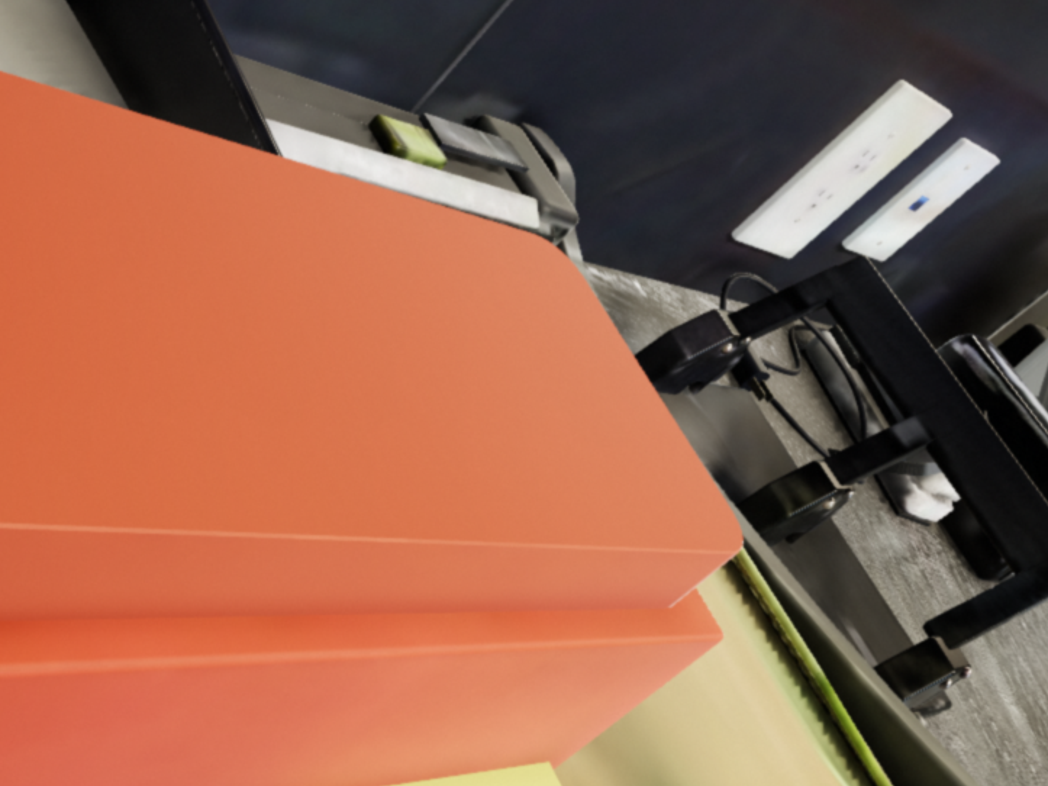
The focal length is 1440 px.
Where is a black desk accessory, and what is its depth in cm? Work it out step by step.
Pixel: (937, 428)
Edges: (745, 306), (986, 633)
Span in pixels = sqrt((986 - 745)^2 + (633 - 306)^2) = 406 px
True span ≈ 22.6 cm
Depth = focal length * true span / span in pixels = 1440 * 22.6 / 406 = 80.2 cm
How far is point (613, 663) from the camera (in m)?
0.27
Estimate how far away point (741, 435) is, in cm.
88.4
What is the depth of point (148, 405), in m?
0.18
